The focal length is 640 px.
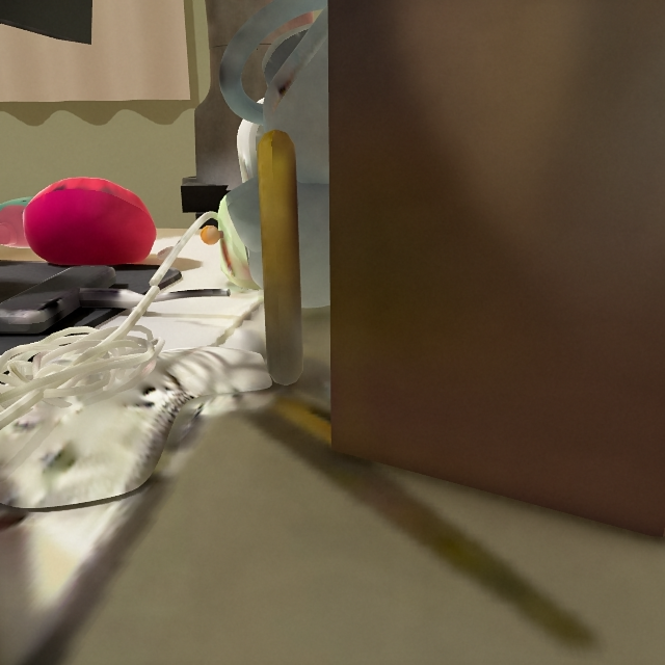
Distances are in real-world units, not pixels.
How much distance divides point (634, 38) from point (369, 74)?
5.1 centimetres

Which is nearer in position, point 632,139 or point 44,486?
point 632,139

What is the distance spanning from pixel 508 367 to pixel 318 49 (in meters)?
0.142

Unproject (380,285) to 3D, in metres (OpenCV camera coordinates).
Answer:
(0.011, -0.011, 0.146)

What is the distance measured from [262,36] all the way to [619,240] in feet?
0.584

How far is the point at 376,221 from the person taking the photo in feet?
0.466

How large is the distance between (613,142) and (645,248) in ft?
0.066

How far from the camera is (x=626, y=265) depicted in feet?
0.390

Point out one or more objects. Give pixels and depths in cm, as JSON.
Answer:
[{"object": "white wire", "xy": [36, 396], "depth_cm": 16.5}, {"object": "pink-red oval shell", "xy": [100, 214], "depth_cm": 34.9}, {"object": "coiled white cord", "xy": [85, 417], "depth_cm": 16.9}, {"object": "black rounded bar", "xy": [30, 303], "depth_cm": 25.9}, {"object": "white cable", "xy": [195, 224], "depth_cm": 29.5}]

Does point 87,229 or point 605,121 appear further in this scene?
point 87,229

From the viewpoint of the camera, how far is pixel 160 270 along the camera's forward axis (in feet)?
0.794

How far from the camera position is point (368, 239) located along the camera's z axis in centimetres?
14.4

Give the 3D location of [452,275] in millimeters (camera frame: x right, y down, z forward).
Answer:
(26, -12, 137)

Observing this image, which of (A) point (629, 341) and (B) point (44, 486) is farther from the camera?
(B) point (44, 486)

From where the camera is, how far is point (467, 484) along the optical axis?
14.9 centimetres

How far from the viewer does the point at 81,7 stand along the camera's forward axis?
0.850 feet

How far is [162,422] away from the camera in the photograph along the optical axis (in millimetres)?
174

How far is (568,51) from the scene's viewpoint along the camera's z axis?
0.114 m
